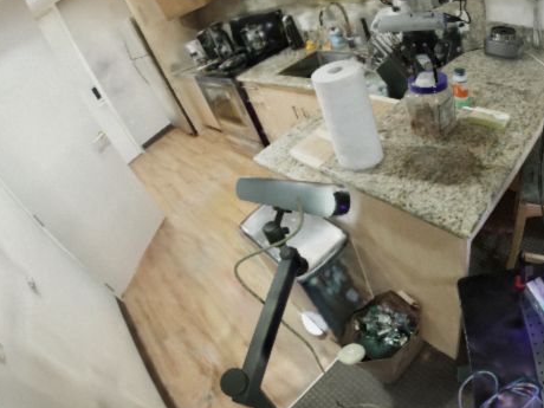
[request] Estimate the camera's range to pixel 426,8.
Options: 555 millimeters | 929 millimeters | 1555 millimeters
[reply] 555 millimeters
[request] Which has more distance from the camera: pixel 256,69 or the container near 436,108?
Options: the container near 436,108 | pixel 256,69
[reply] pixel 256,69
[request] Is pixel 292,19 or is pixel 351,136 the farther one from the camera?
Options: pixel 351,136 | pixel 292,19
[reply] pixel 292,19
[request] Can you tell how far the white paper towel roll near 338,78 is from the camera?
Options: 742 millimeters | 387 millimeters
[reply] 742 millimeters
[request] In three-dimensional space, how far apart are the container near 436,108 and the white paper towel roll near 338,78?
Options: 292 millimeters | 154 millimeters
[reply] 292 millimeters
[request] From the camera, how far is pixel 466,111?
Options: 926 millimeters | 1361 millimeters
[reply] 926 millimeters
[request] From the camera, how far is pixel 494,371?
Options: 577 millimeters | 98 millimeters | 177 millimeters | 319 millimeters
[reply] 577 millimeters
[request] What distance separates pixel 455,86 from the camera?
Options: 506 millimeters | 930 millimeters
[reply] 930 millimeters
